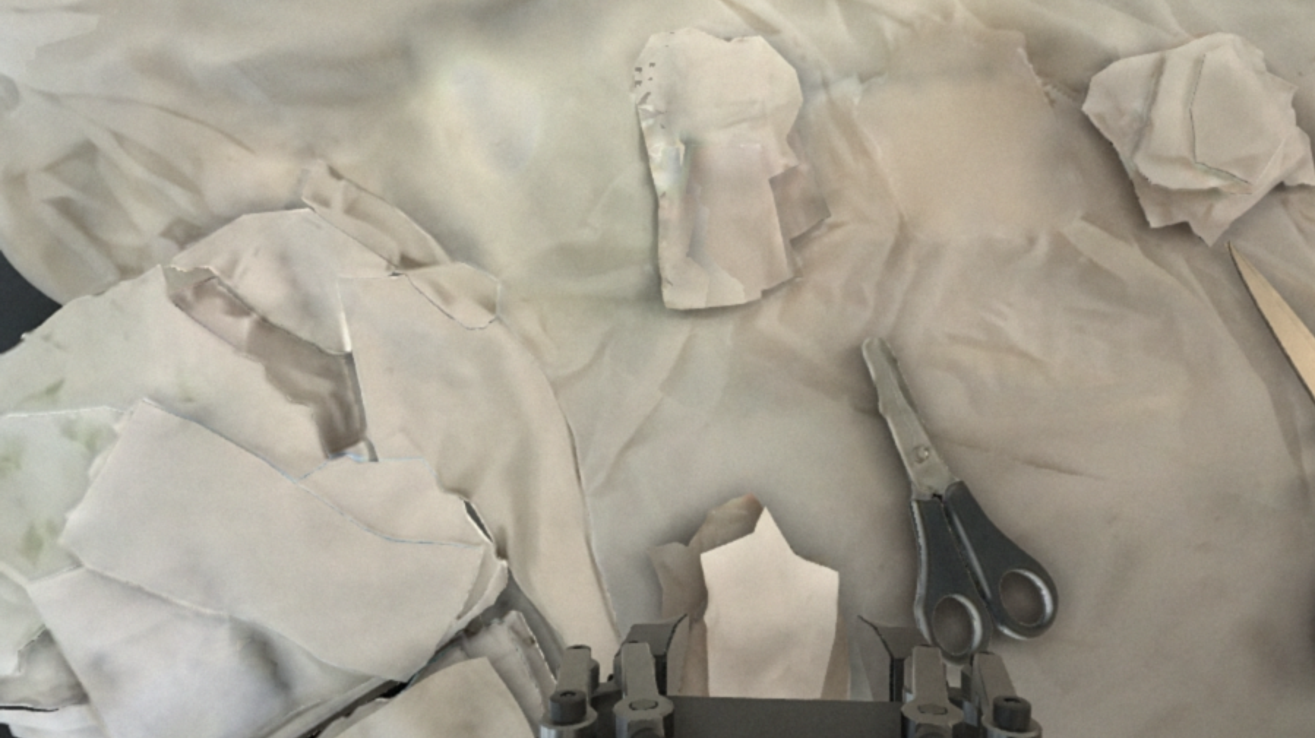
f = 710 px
Not the length, the width: how wide is the cut cloth near x=699, y=252? Tell me briefly. Maybe 49 millimeters.
Report the depth value at the cloth offcut near x=202, y=491. Answer in a sentence. Its depth is about 215 millimeters.
The cloth offcut near x=202, y=491: how wide? Tell me briefly. Around 47 millimeters across.
How distant is the cloth offcut near x=202, y=491 from the small black handled scissors near x=900, y=409? Answer in a sentence. It comes to 237 millimeters.
